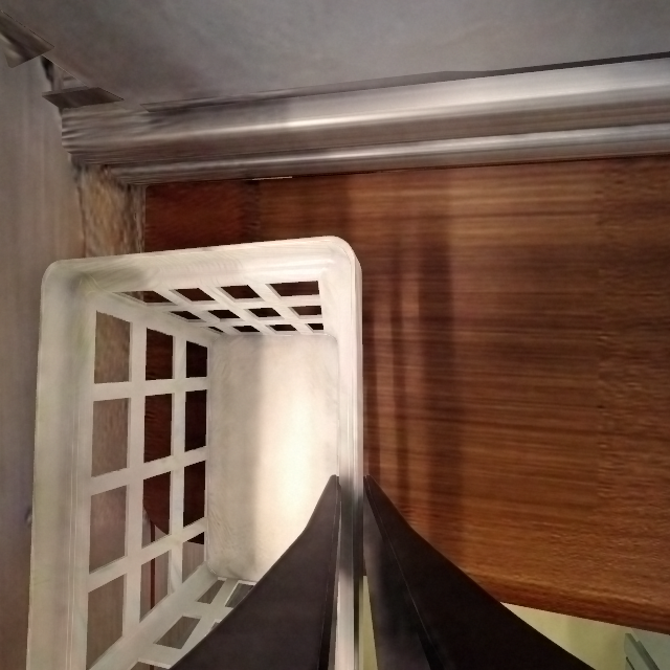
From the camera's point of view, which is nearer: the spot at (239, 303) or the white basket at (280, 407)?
the spot at (239, 303)
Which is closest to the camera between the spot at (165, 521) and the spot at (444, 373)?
the spot at (444, 373)
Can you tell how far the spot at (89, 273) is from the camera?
12.3 centimeters
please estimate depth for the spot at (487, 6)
8.5 centimeters
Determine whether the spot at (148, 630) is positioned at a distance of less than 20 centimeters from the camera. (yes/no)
yes
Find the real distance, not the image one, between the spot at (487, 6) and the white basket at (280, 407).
14.3 centimeters
